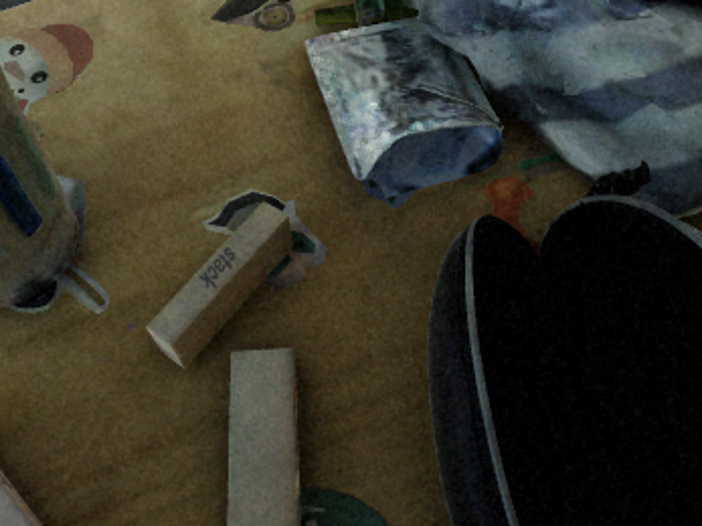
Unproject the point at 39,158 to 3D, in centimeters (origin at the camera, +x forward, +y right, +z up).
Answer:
(24.9, -13.2, 4.1)

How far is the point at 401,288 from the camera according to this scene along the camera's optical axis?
27.9 centimetres

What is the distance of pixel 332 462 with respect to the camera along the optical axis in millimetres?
237

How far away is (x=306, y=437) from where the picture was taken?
0.24m

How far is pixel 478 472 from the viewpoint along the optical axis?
178mm

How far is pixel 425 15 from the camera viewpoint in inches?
13.42

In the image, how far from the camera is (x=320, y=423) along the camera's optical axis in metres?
0.24

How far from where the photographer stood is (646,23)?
0.906 ft

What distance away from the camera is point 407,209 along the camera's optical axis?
30.2 centimetres

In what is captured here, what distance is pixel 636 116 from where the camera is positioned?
307 millimetres
